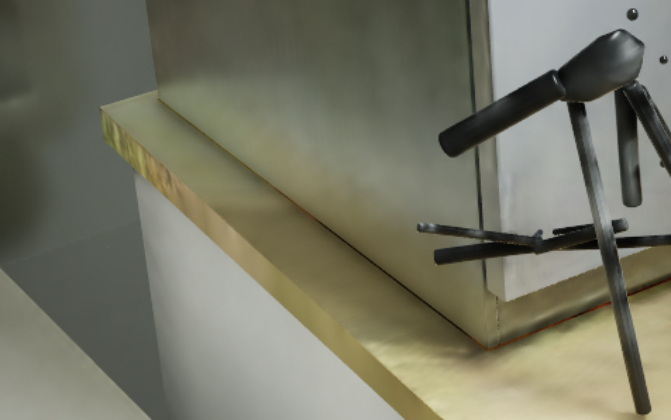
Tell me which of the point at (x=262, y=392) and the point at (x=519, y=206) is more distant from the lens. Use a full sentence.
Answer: As for the point at (x=262, y=392) and the point at (x=519, y=206), the farther away is the point at (x=262, y=392).
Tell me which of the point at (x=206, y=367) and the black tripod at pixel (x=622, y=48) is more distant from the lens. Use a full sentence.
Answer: As for the point at (x=206, y=367) and the black tripod at pixel (x=622, y=48), the farther away is the point at (x=206, y=367).
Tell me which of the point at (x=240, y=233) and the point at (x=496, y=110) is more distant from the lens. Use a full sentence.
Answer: As for the point at (x=240, y=233) and the point at (x=496, y=110), the farther away is the point at (x=240, y=233).
